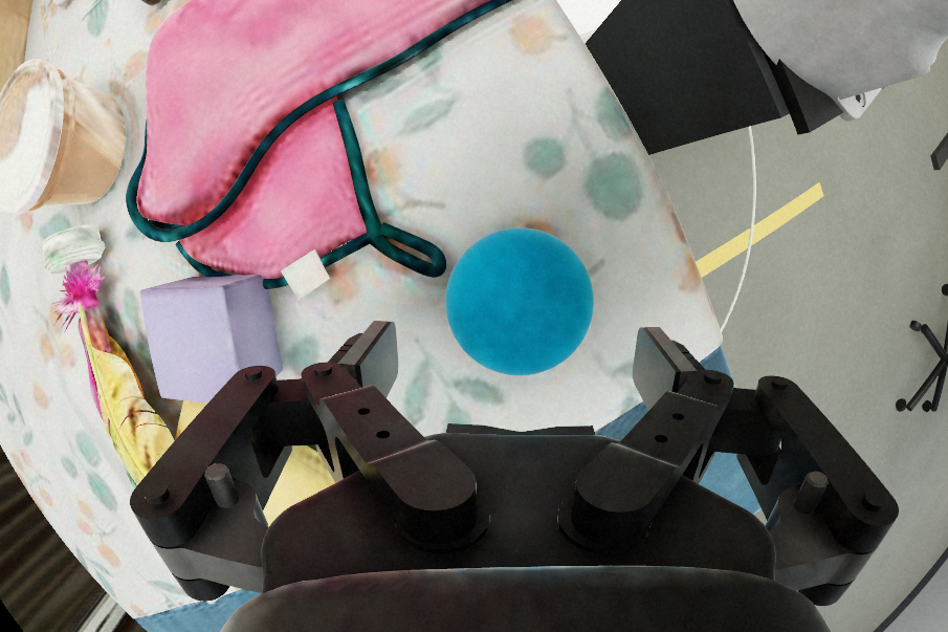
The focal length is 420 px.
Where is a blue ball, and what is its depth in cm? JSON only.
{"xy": [539, 312], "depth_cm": 14.5}
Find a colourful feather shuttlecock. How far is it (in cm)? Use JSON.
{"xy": [142, 440], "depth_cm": 14.8}
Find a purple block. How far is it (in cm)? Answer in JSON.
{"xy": [192, 309], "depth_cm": 13.9}
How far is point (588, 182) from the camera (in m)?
0.21
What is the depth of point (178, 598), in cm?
18.9
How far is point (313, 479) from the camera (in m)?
0.17
